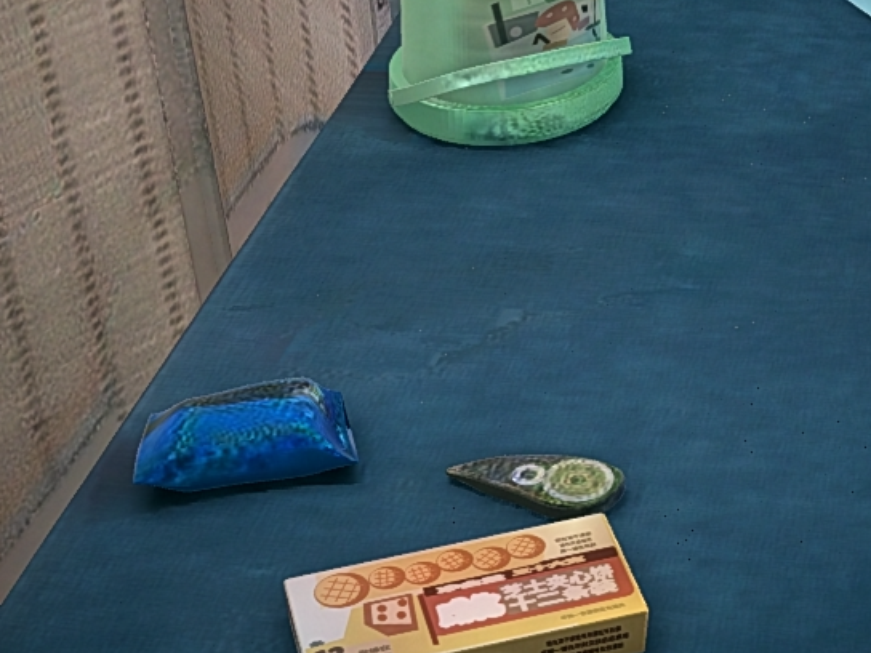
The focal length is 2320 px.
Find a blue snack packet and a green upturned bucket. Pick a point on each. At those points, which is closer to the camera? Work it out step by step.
Blue snack packet: pixel (264, 436), depth ≈ 112.9 cm
Green upturned bucket: pixel (540, 23), depth ≈ 140.2 cm
Comparison: 112.9 < 140.2
Closer to the camera: blue snack packet
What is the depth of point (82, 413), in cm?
168.7
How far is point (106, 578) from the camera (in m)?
1.09
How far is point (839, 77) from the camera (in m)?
1.48
